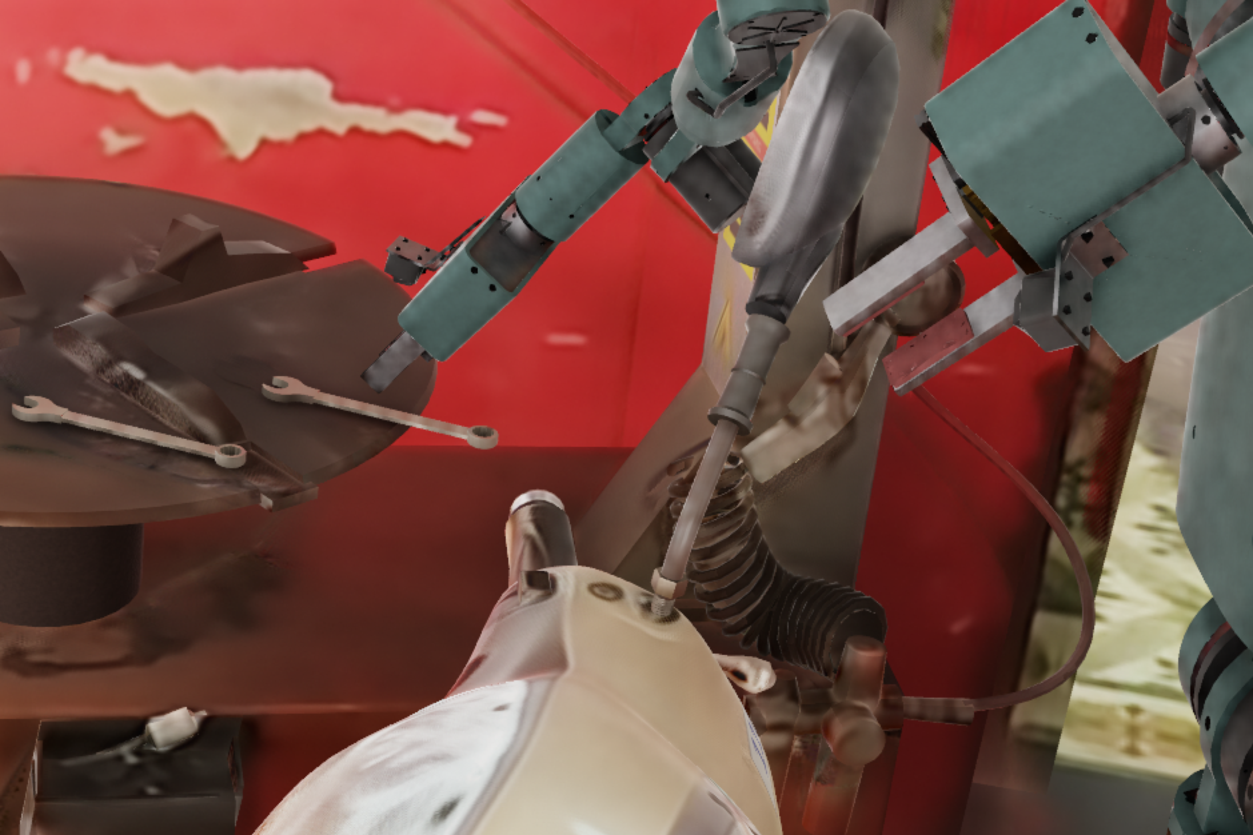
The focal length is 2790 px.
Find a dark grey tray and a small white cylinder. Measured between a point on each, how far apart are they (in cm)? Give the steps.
Dark grey tray: at (68, 830), depth ≈ 189.4 cm
Small white cylinder: at (164, 736), depth ≈ 194.4 cm
Gap across the image ≈ 8.0 cm
Depth gap = 194.4 - 189.4 = 5.0 cm
Distance = √(gap across the image² + depth gap²) = √(8.0² + 5.0²) = 9.4 cm
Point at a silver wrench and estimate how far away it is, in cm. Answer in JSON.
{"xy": [302, 394], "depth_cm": 194.9}
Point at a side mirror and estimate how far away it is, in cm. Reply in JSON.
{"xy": [838, 86], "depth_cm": 117.9}
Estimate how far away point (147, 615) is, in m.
2.062
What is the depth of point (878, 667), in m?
2.034
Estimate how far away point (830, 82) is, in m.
1.177
